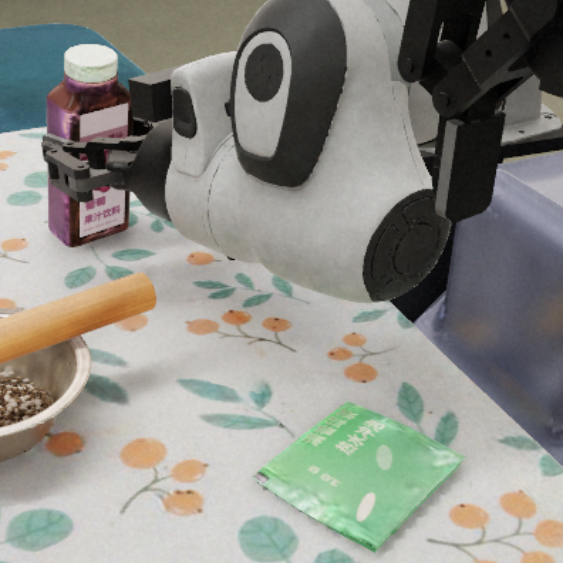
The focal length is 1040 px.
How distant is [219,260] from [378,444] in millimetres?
249

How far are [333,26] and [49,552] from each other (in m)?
0.323

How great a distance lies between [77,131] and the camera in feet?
2.544

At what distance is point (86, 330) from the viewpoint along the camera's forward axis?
0.647 metres

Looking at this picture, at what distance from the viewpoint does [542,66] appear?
1.043ft

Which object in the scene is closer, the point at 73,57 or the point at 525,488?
the point at 525,488

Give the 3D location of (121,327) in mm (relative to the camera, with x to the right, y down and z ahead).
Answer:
(-115, 33, 743)

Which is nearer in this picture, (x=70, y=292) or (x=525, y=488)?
(x=525, y=488)

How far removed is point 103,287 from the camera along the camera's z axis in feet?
2.156

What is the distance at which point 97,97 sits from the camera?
77.2cm

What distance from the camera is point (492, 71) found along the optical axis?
1.069 ft

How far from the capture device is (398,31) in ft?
1.909

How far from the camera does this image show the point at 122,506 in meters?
0.592

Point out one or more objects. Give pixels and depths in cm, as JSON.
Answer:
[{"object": "steel bowl", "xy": [73, 371], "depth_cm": 63.5}, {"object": "green packet", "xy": [349, 485], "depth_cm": 60.6}]

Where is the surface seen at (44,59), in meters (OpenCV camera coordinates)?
(-0.284, -0.268, 1.222)

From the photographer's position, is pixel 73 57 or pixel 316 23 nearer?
pixel 316 23

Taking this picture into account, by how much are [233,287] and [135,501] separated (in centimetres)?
24.0

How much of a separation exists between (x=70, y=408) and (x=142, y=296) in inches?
3.39
